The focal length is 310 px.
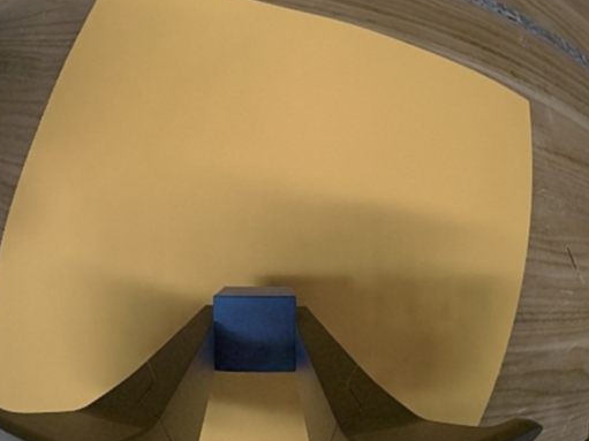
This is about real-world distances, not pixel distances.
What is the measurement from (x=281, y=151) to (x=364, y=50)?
0.260ft

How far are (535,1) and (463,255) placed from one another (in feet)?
0.898

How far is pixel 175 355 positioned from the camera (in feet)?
0.230

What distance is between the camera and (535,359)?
0.506 feet

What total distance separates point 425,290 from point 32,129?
238 millimetres

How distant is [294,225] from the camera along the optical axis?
0.473ft

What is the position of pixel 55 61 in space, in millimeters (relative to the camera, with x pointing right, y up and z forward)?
(-152, 97, 139)

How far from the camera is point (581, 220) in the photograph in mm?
168

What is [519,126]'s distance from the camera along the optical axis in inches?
6.51

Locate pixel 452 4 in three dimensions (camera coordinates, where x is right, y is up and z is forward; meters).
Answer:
(0.123, 0.154, 0.173)

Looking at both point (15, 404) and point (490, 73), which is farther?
point (490, 73)

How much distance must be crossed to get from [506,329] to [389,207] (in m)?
0.109

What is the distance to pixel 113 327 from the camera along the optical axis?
13.0cm

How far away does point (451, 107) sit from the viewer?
160 mm

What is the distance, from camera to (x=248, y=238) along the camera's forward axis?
0.142 meters

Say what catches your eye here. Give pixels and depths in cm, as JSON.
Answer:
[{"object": "blue block", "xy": [254, 312], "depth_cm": 9.1}]

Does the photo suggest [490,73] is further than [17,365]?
Yes
